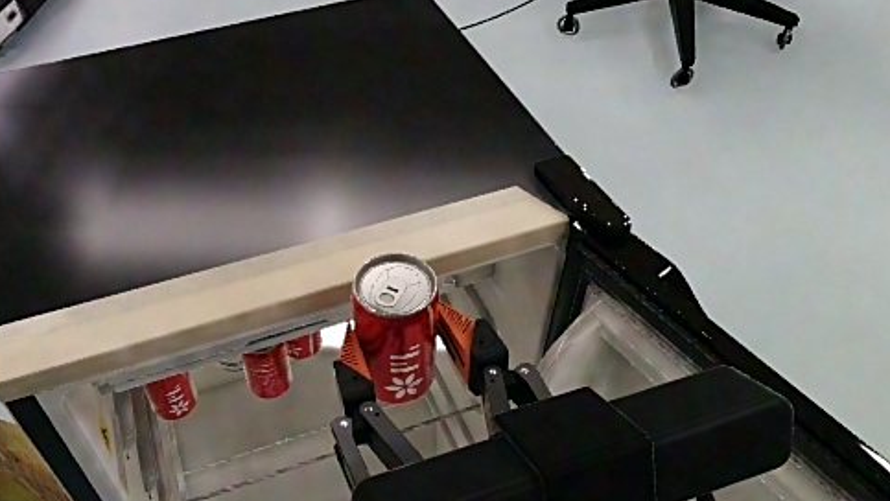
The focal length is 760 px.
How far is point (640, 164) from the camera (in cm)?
185.4
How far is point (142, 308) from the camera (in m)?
0.539
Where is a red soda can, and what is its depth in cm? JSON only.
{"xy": [393, 317], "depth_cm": 45.7}
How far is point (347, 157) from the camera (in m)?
0.645
